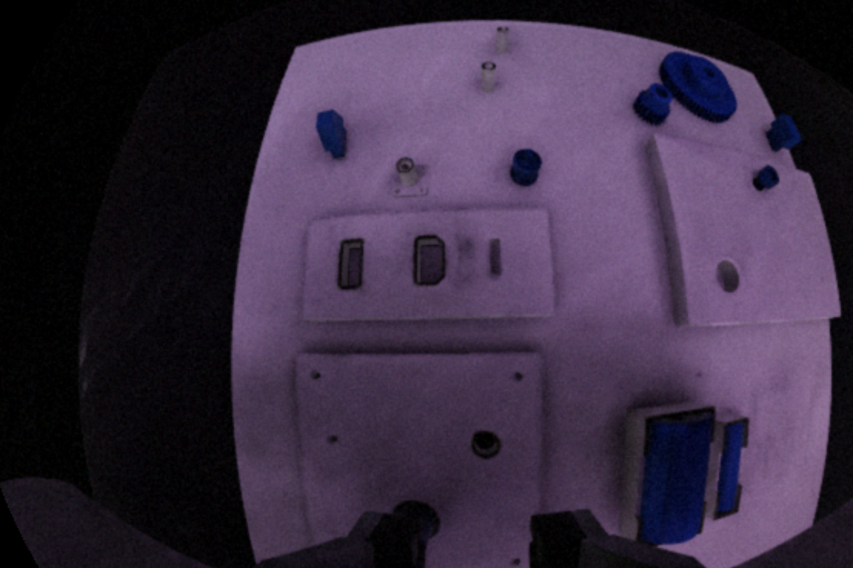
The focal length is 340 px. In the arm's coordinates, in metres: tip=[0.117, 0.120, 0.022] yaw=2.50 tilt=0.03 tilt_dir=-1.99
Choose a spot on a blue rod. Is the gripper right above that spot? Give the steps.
Blue rod: pixel (732, 451)
Spot straight below the gripper: (477, 467)
Error right in the picture: about 0.129 m
Error up in the picture: about -0.006 m, ignoring height (the point only appears above the landing spot because of the viewpoint)
Picture right, in the arm's axes = (cos(yaw), sin(yaw)) = (cos(2.50), sin(2.50)) = (-0.801, 0.598)
Picture up, in the arm's axes = (-sin(yaw), cos(yaw)) = (-0.598, -0.801)
Move = error right * picture right + error up * picture up = 0.129 * (-0.801, 0.598) + (-0.006) * (-0.598, -0.801) = (-0.100, 0.082) m
Goal = tip + move = (0.117, 0.120) + (-0.100, 0.082) = (0.017, 0.202) m
Length of the move = sqrt((-0.100)^2 + 0.082^2) = 0.129 m
Lined up (within 0.02 m)? 0.129 >= 0.02, so no
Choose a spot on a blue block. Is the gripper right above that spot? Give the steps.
Blue block: pixel (330, 134)
Spot straight below the gripper: (477, 467)
Error right in the picture: about -0.072 m
Error up in the picture: about 0.157 m
Picture right, in the arm's axes = (cos(yaw), sin(yaw)) = (cos(2.50), sin(2.50)) = (-0.801, 0.598)
Picture up, in the arm's axes = (-sin(yaw), cos(yaw)) = (-0.598, -0.801)
Move = error right * picture right + error up * picture up = -0.072 * (-0.801, 0.598) + 0.157 * (-0.598, -0.801) = (-0.036, -0.169) m
Goal = tip + move = (0.117, 0.120) + (-0.036, -0.169) = (0.081, -0.049) m
Length of the move = sqrt((-0.036)^2 + (-0.169)^2) = 0.173 m
Lined up (within 0.02 m)? 0.173 >= 0.02, so no
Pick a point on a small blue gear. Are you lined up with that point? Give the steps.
Small blue gear: pixel (656, 110)
Spot straight below the gripper: (477, 467)
Error right in the picture: about 0.108 m
Error up in the picture: about 0.185 m
Picture right, in the arm's axes = (cos(yaw), sin(yaw)) = (cos(2.50), sin(2.50)) = (-0.801, 0.598)
Picture up, in the arm's axes = (-sin(yaw), cos(yaw)) = (-0.598, -0.801)
Move = error right * picture right + error up * picture up = 0.108 * (-0.801, 0.598) + 0.185 * (-0.598, -0.801) = (-0.197, -0.084) m
Goal = tip + move = (0.117, 0.120) + (-0.197, -0.084) = (-0.080, 0.036) m
Length of the move = sqrt((-0.197)^2 + (-0.084)^2) = 0.214 m
Lined up (within 0.02 m)? 0.214 >= 0.02, so no
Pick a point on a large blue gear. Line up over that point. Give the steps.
Large blue gear: pixel (692, 86)
Spot straight below the gripper: (477, 467)
Error right in the picture: about 0.147 m
Error up in the picture: about 0.217 m
Picture right, in the arm's axes = (cos(yaw), sin(yaw)) = (cos(2.50), sin(2.50)) = (-0.801, 0.598)
Picture up, in the arm's axes = (-sin(yaw), cos(yaw)) = (-0.598, -0.801)
Move = error right * picture right + error up * picture up = 0.147 * (-0.801, 0.598) + 0.217 * (-0.598, -0.801) = (-0.248, -0.086) m
Goal = tip + move = (0.117, 0.120) + (-0.248, -0.086) = (-0.131, 0.034) m
Length of the move = sqrt((-0.248)^2 + (-0.086)^2) = 0.262 m
Lined up already (within 0.02 m)? 0.262 >= 0.02, so no
